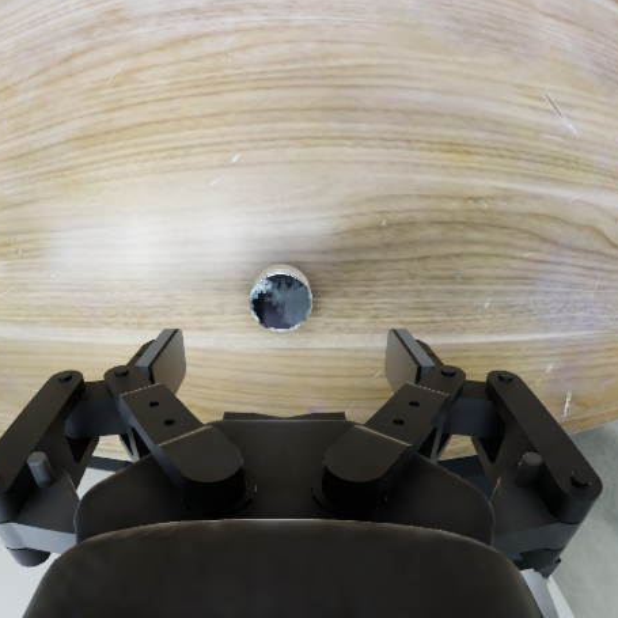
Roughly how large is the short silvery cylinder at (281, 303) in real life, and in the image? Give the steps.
Physical span: about 3.8 cm
Edges: (281, 264), (281, 331)
Apparent span = 331 - 264 = 67 px
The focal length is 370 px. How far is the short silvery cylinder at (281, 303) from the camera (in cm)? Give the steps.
Depth = focal length * physical span / apparent span = 370 * 3.8 / 67 = 21.0 cm
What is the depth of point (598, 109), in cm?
18.3
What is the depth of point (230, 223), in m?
0.21
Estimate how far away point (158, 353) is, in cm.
12.1
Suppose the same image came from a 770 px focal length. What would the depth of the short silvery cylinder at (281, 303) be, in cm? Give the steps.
Depth = focal length * physical span / apparent span = 770 * 3.8 / 67 = 43.7 cm
